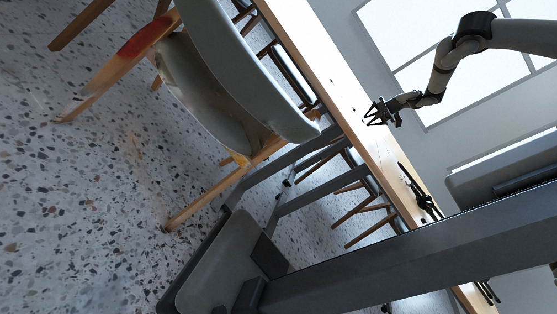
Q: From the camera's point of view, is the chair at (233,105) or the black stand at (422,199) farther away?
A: black stand
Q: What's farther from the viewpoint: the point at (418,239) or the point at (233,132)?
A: point at (233,132)
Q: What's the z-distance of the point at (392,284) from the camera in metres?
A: 0.635
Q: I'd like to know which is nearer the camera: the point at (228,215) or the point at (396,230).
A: point at (228,215)
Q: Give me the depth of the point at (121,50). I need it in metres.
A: 0.796
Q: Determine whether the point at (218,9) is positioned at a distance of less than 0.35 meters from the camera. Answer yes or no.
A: no
